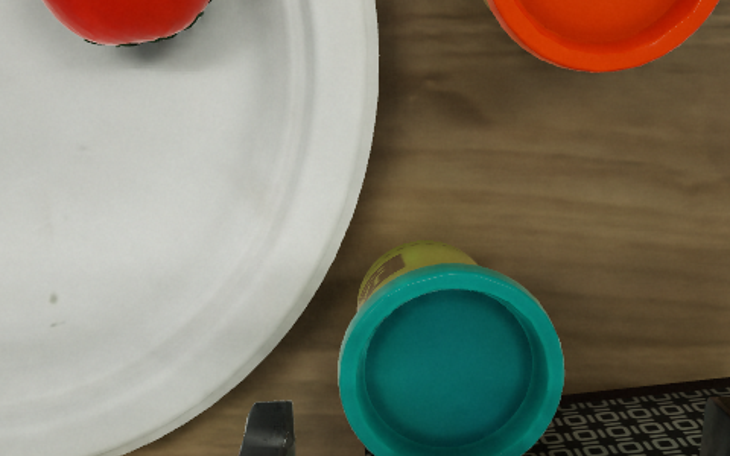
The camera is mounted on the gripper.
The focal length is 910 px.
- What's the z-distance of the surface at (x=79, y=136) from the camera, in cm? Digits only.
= 23.8
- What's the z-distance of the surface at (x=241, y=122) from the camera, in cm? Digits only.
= 24.0
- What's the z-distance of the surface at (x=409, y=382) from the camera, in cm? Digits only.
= 20.8
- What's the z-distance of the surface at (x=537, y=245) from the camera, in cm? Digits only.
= 25.4
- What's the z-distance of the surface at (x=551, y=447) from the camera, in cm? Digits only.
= 22.9
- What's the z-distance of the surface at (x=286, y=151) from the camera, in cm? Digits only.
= 22.9
